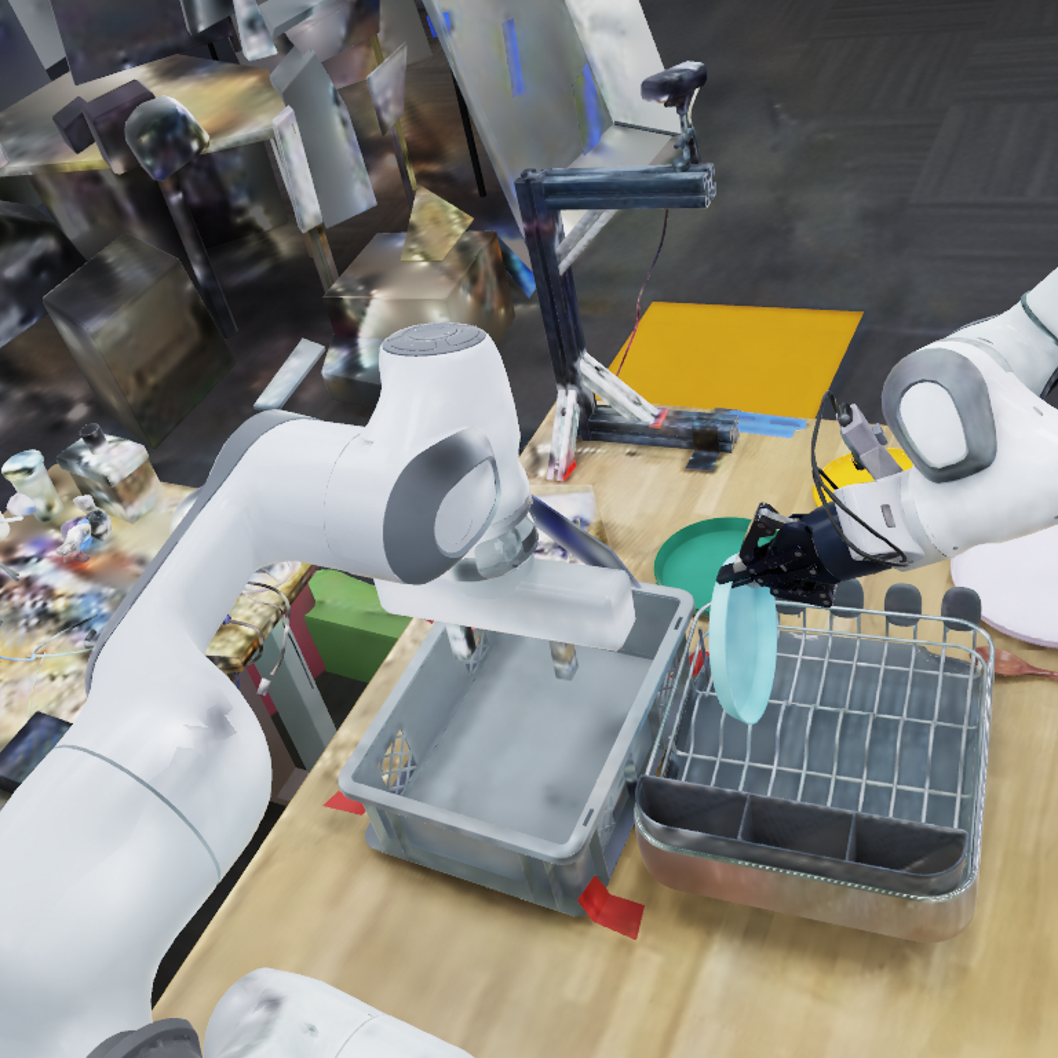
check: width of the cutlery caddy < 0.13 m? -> Yes.
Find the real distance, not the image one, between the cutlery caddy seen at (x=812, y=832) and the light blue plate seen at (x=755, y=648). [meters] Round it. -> 0.2 m.
